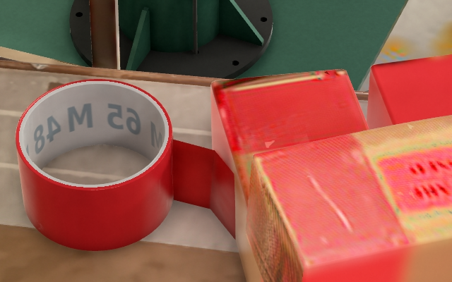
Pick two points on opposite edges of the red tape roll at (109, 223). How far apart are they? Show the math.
True size ~ 11.4 cm
Opposite edges: (19, 171), (218, 155)
Size in pixels = sqrt((218 - 19)**2 + (171 - 155)**2) = 200 px
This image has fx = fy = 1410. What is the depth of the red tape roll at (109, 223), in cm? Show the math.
Depth = focal length * true size / size in pixels = 1410 * 11.4 / 200 = 80.4 cm
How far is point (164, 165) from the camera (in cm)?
80.3
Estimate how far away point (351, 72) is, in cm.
168.8
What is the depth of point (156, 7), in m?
1.644
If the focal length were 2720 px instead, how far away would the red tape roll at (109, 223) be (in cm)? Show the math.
Depth = focal length * true size / size in pixels = 2720 * 11.4 / 200 = 155.0 cm
